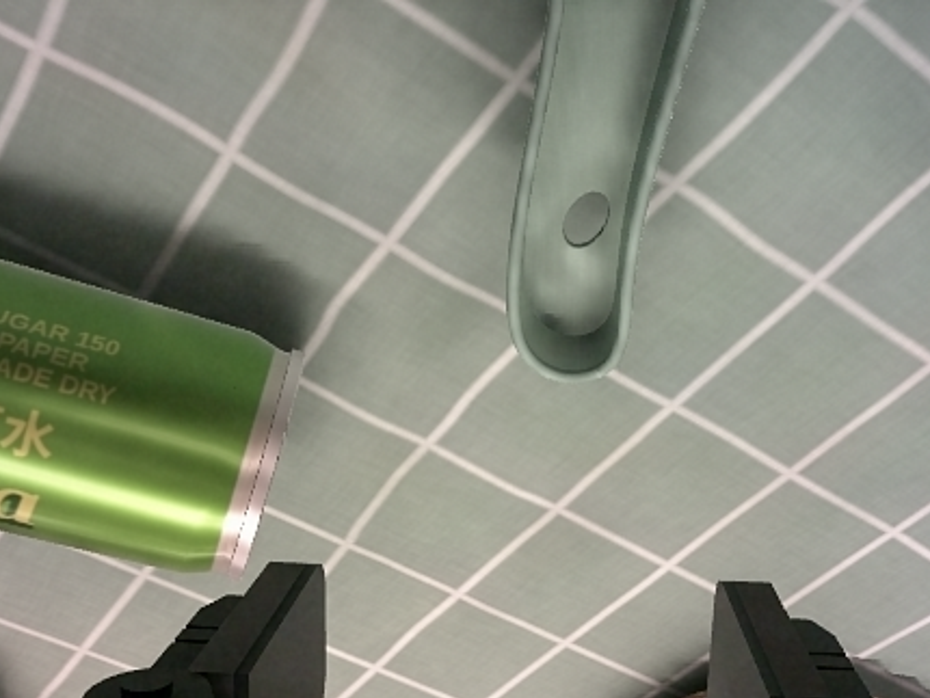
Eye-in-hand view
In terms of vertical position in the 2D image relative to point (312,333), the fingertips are further down.
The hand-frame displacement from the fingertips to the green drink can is 3 inches to the left, 1 inch up and 3 inches forward.
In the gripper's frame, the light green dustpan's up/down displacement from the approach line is 3 inches up.
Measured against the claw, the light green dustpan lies right.
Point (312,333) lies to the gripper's left.
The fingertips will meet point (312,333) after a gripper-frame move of 2 inches to the left, 1 inch up and 5 inches forward.
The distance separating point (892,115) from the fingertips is 5 inches.
